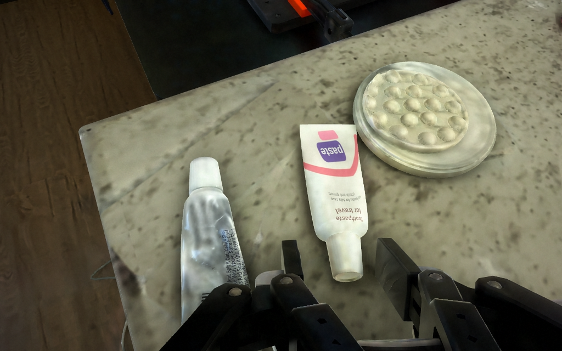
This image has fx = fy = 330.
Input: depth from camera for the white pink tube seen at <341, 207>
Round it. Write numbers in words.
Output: Seventeen centimetres.
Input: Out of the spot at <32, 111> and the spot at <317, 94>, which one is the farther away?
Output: The spot at <32, 111>.
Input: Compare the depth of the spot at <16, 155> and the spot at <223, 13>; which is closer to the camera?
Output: The spot at <223, 13>.
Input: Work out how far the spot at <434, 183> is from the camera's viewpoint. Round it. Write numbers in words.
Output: Twenty centimetres.
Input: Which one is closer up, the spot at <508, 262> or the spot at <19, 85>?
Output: The spot at <508, 262>.
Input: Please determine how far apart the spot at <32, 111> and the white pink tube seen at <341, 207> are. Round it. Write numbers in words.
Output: One hundred fifty-one centimetres.
